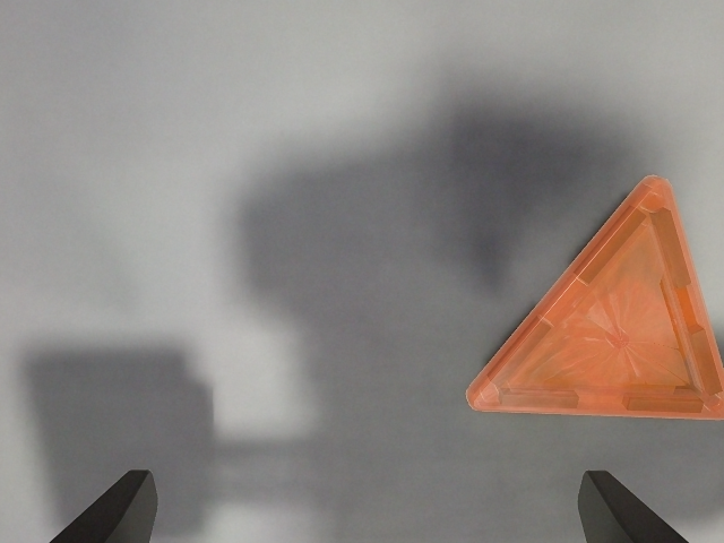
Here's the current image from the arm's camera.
In this image, the depth of the orange triangle tile located at x=623, y=312 is roughly 14 centimeters.
In the depth comparison of the spot at x=474, y=492 and the spot at x=639, y=111, the closer one is the spot at x=639, y=111.
From the lens, the spot at x=457, y=122 is about 13 centimeters away.
